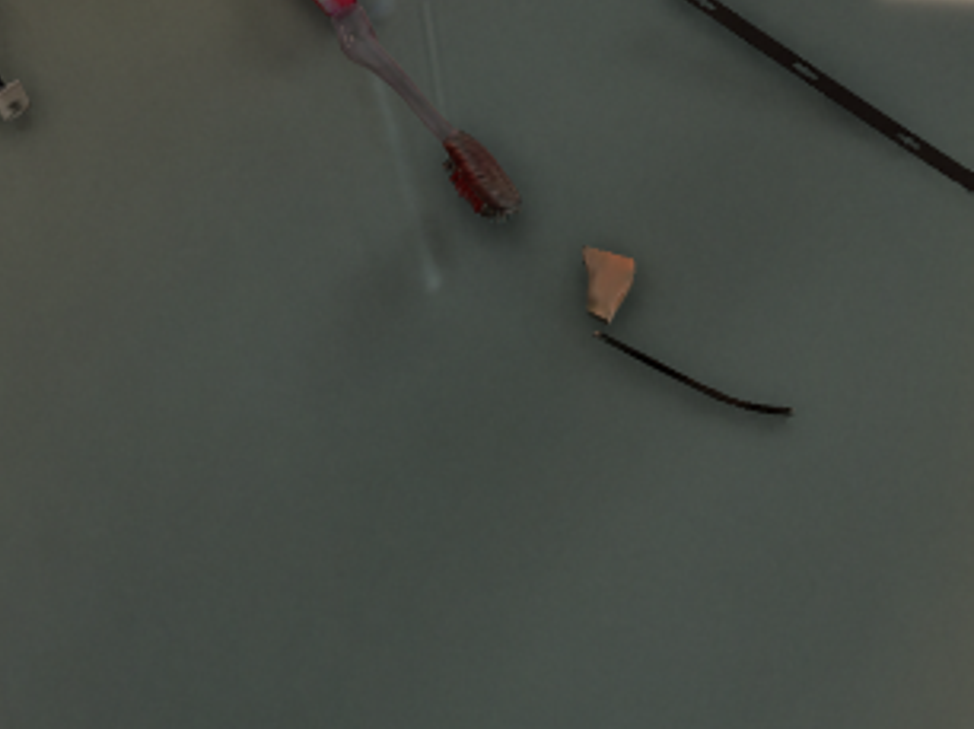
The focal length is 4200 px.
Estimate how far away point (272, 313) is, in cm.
133.6
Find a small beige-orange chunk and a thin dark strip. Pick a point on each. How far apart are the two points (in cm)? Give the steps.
Small beige-orange chunk: pixel (609, 294), depth ~ 131.7 cm
Thin dark strip: pixel (829, 87), depth ~ 133.7 cm
Difference in the image plane ~ 9.7 cm
Depth difference = 133.7 - 131.7 = 2.0 cm
Straight-line distance = sqrt(difference in the image plane**2 + depth difference**2) = sqrt(9.7**2 + 2.0**2) = 9.9 cm
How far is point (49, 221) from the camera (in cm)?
135.6
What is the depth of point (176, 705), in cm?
129.3
